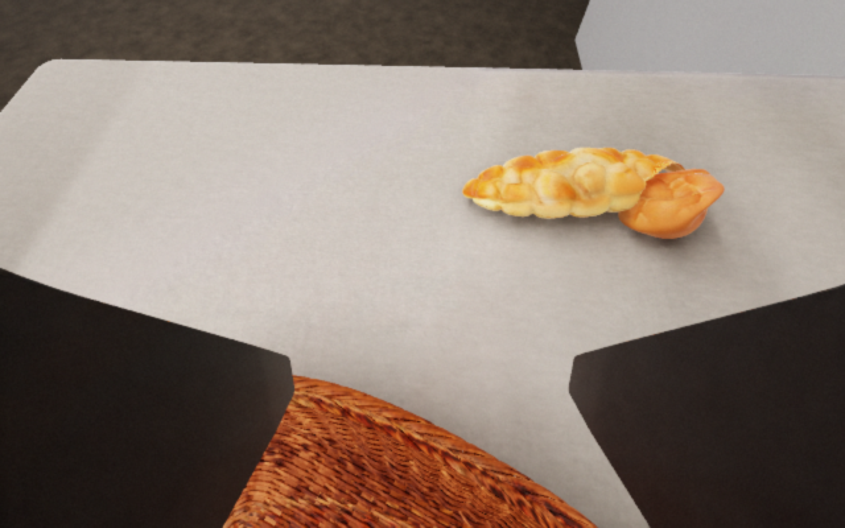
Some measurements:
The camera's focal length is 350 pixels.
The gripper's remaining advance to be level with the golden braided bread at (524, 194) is 22.7 cm.
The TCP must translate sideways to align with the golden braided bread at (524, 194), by 8.5 cm right.
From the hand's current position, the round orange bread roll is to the right.
